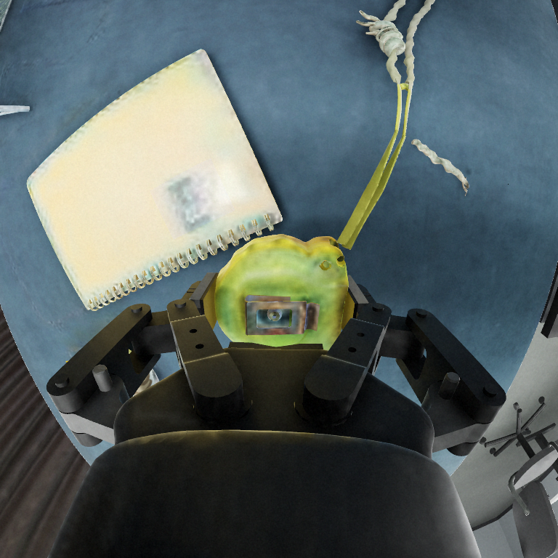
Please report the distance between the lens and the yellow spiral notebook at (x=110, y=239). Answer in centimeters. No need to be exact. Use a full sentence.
Measured from the camera, the yellow spiral notebook at (x=110, y=239) is 20 cm away.
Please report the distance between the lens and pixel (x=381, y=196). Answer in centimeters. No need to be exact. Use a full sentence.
Measured from the camera, pixel (x=381, y=196) is 20 cm away.
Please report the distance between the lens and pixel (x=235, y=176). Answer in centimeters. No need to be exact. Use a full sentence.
Measured from the camera, pixel (x=235, y=176) is 19 cm away.
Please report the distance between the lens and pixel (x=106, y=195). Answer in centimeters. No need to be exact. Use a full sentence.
Measured from the camera, pixel (x=106, y=195) is 19 cm away.
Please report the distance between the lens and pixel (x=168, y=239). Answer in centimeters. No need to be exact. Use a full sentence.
Measured from the camera, pixel (x=168, y=239) is 20 cm away.
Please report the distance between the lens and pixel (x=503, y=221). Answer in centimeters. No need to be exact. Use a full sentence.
Measured from the camera, pixel (x=503, y=221) is 20 cm away.
